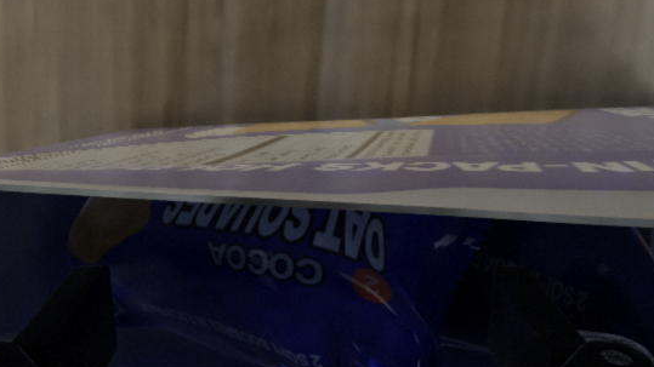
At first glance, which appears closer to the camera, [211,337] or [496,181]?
[496,181]

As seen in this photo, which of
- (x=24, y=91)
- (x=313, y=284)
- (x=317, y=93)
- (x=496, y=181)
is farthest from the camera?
(x=24, y=91)

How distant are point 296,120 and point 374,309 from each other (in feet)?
0.344

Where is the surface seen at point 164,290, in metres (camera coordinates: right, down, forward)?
(-0.039, 0.026, 0.154)

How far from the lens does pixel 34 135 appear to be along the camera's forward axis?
0.785ft

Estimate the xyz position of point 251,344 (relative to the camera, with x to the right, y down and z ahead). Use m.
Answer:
(-0.018, 0.038, 0.150)

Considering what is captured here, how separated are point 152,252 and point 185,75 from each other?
0.093 metres

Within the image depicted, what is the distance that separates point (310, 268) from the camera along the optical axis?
0.126m

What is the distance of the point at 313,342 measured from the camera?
13.4 centimetres

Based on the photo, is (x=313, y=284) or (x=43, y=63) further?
(x=43, y=63)

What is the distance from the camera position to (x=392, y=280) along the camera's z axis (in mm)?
131

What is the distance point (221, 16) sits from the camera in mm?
218

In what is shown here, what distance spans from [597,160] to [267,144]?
0.203 feet

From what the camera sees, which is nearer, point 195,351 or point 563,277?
point 563,277

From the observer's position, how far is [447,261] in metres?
0.150

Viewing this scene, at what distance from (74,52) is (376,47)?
0.356ft

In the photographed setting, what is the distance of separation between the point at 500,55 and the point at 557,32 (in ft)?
0.058

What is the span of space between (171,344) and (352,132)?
4.17 inches

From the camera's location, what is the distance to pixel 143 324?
0.184 m

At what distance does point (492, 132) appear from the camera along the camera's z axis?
0.115 m

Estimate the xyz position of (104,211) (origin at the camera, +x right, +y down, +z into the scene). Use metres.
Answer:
(-0.057, 0.007, 0.164)

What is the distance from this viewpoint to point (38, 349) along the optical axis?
0.108 metres

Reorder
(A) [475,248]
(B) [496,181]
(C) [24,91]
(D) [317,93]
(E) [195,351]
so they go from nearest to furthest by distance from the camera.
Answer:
(B) [496,181], (A) [475,248], (E) [195,351], (D) [317,93], (C) [24,91]
